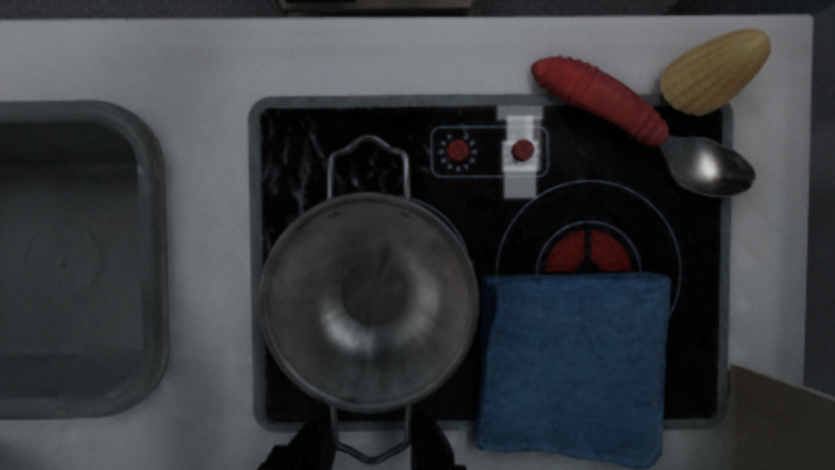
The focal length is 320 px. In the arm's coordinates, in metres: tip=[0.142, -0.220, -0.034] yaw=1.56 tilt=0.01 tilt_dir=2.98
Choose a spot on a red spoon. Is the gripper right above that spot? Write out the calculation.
Red spoon: at (713, 174)
Going straight down, the gripper lands at: (377, 401)
Error right in the image ~ 0.190 m
Error up in the image ~ 0.131 m
Image right, in the arm's axes = (cos(yaw), sin(yaw)) = (cos(1.56), sin(1.56)) = (0.011, 1.000)
Image up, in the arm's axes = (-sin(yaw), cos(yaw)) = (-1.000, 0.011)
Move = error right * image right + error up * image up = 0.190 * (0.011, 1.000) + 0.131 * (-1.000, 0.011) = (-0.129, 0.191) m
Goal = tip + move = (0.142, -0.220) + (-0.129, 0.191) = (0.013, -0.029) m
Length of the move = sqrt((-0.129)**2 + 0.191**2) = 0.230 m
Lined up (within 0.02 m)? 0.230 >= 0.02, so no
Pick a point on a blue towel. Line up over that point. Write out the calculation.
Blue towel: at (580, 363)
Going straight down, the gripper lands at: (377, 401)
Error right in the image ~ 0.114 m
Error up in the image ~ 0.025 m
Image right, in the arm's axes = (cos(yaw), sin(yaw)) = (cos(1.56), sin(1.56)) = (0.011, 1.000)
Image up, in the arm's axes = (-sin(yaw), cos(yaw)) = (-1.000, 0.011)
Move = error right * image right + error up * image up = 0.114 * (0.011, 1.000) + 0.025 * (-1.000, 0.011) = (-0.024, 0.114) m
Goal = tip + move = (0.142, -0.220) + (-0.024, 0.114) = (0.118, -0.106) m
Length of the move = sqrt((-0.024)**2 + 0.114**2) = 0.116 m
Already lined up (within 0.02 m)? 0.116 >= 0.02, so no
